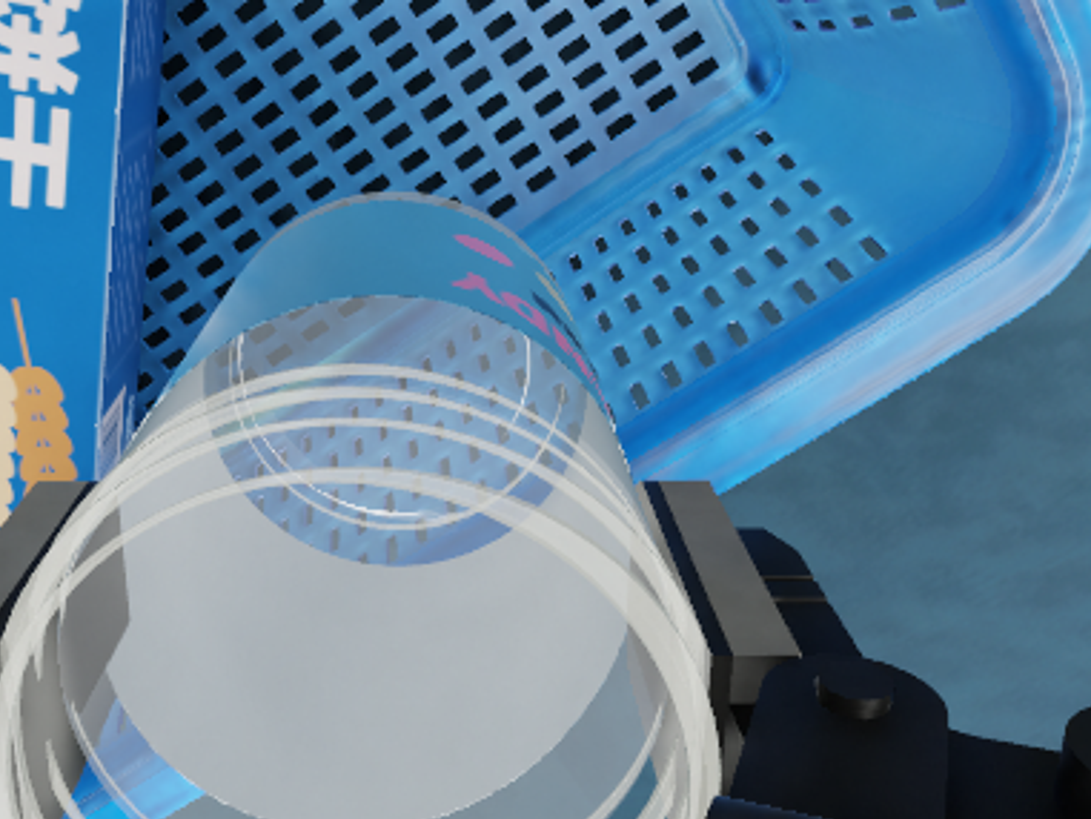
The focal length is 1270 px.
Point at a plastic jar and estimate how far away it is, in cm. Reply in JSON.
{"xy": [362, 654], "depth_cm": 10.8}
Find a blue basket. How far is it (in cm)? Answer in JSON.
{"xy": [929, 158], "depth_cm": 25.4}
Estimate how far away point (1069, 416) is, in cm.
35.4
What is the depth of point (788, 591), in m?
0.110
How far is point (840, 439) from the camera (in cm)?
35.6
